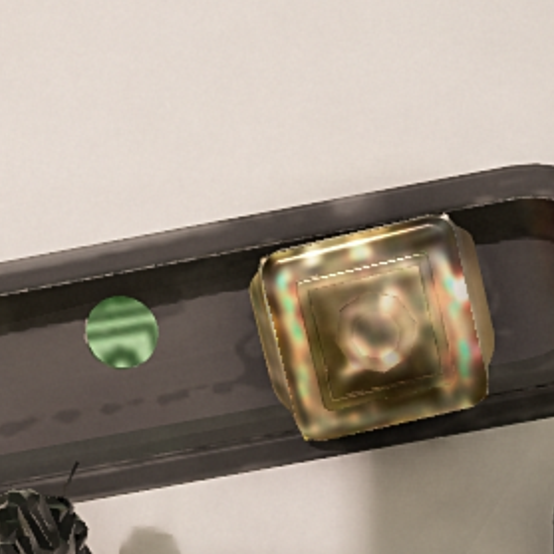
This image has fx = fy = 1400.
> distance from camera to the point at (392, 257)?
0.114 m.
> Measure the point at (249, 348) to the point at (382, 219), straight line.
0.023 m.
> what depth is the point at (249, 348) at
0.139 m.
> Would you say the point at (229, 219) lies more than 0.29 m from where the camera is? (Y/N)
N.
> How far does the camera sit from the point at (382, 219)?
0.123 m.
